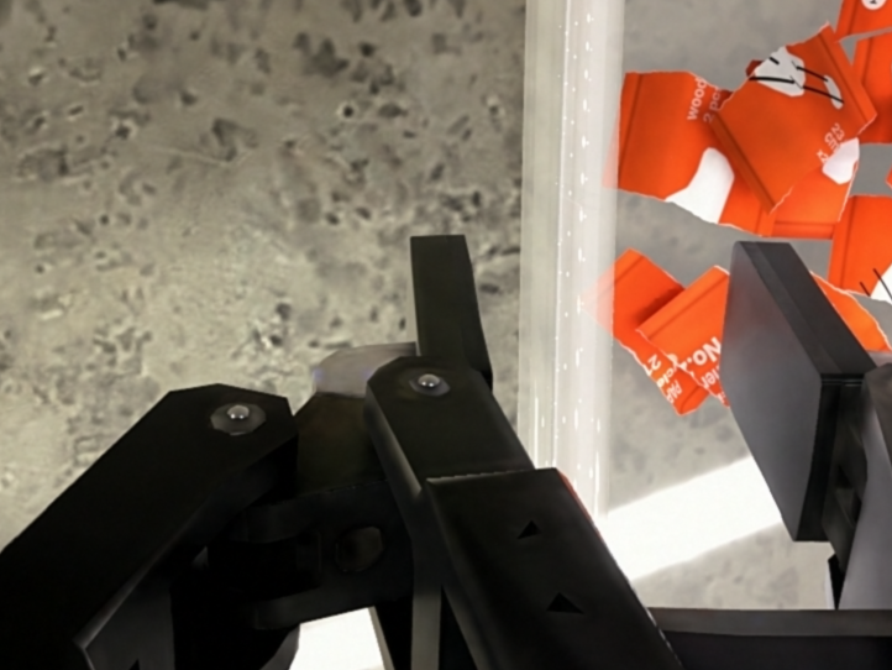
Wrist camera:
how wide the orange packet seen at (x=757, y=132) is? No need to be exact.
2 centimeters.
